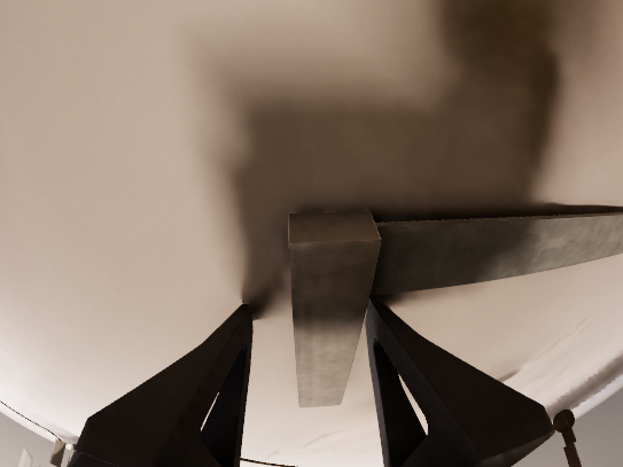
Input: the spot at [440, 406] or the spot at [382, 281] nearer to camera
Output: the spot at [440, 406]
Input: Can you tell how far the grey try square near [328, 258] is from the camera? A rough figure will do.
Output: approx. 0.08 meters
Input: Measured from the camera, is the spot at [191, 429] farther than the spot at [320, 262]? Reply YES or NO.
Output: NO
